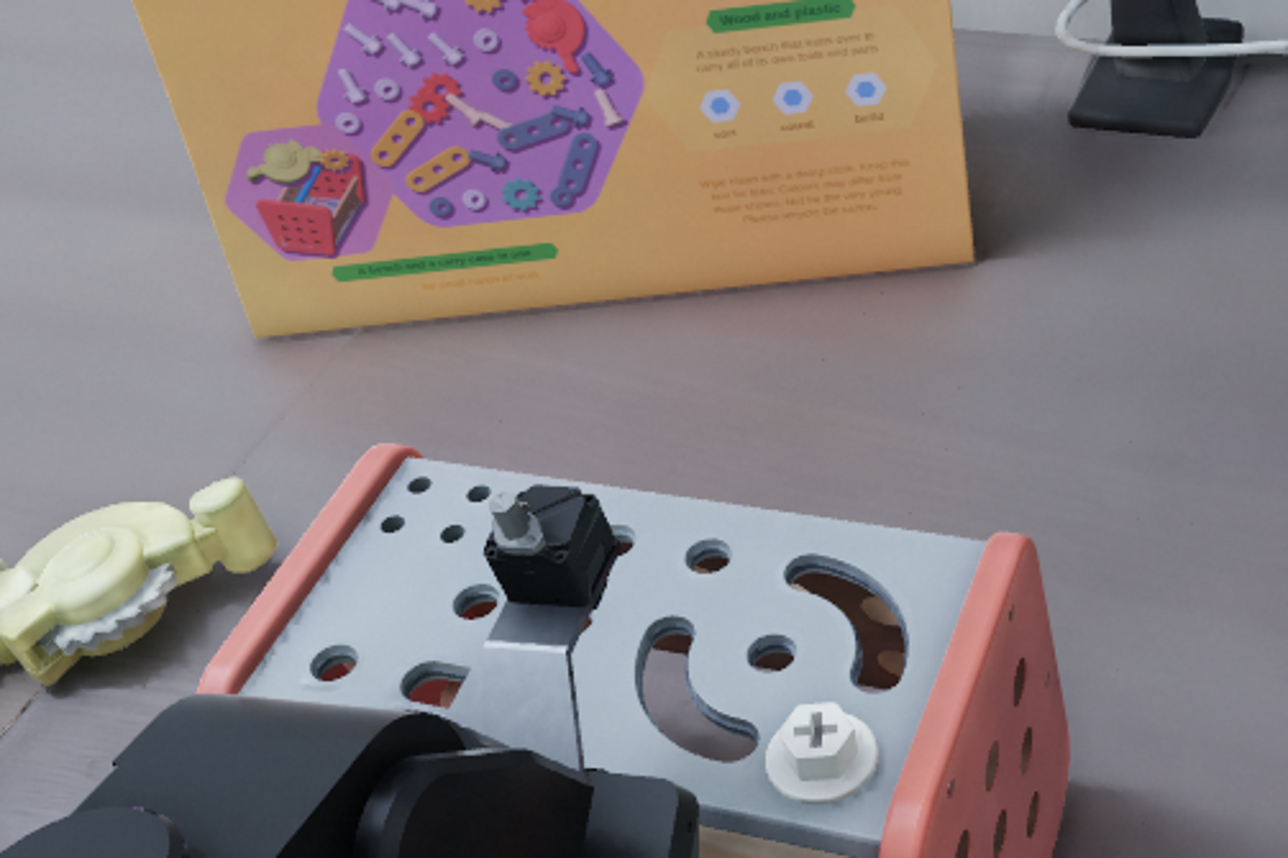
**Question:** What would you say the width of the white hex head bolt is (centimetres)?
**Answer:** 2.9 centimetres

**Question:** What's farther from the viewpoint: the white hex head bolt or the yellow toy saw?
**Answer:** the yellow toy saw

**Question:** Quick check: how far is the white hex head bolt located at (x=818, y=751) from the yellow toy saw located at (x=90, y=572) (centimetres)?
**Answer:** 42.3 centimetres

